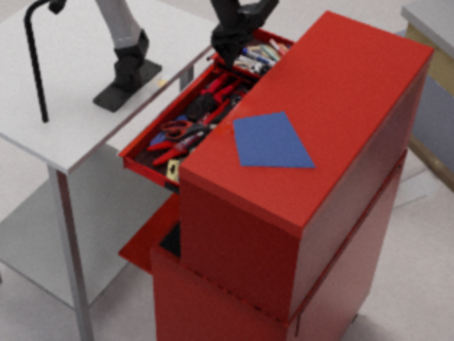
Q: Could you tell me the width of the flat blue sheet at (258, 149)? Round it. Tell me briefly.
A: About 12cm, judging by the image.
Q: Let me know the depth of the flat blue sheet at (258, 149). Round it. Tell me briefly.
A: The camera is 146cm from the flat blue sheet at (258, 149).
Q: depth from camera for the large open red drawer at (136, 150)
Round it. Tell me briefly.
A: 168cm, roughly.
